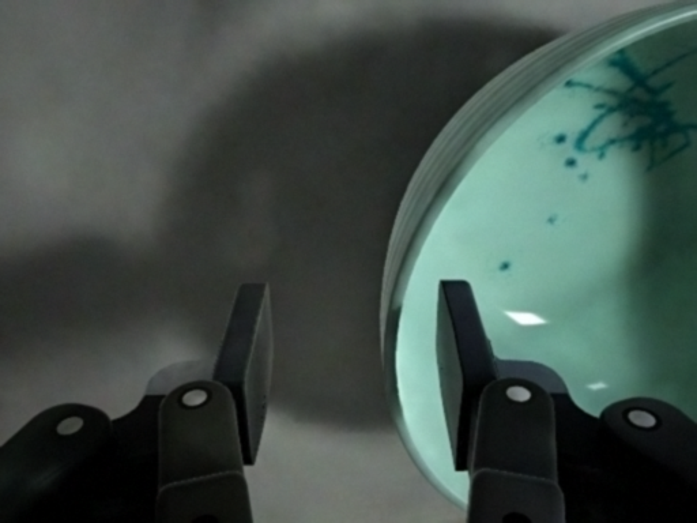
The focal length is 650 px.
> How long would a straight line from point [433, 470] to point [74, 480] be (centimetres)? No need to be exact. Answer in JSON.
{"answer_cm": 10}
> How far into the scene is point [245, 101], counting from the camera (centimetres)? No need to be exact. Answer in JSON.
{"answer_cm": 19}
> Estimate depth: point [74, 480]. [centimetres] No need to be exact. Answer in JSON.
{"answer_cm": 10}
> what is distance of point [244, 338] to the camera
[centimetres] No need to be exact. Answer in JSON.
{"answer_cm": 13}
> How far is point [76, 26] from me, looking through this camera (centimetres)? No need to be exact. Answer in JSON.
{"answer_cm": 17}
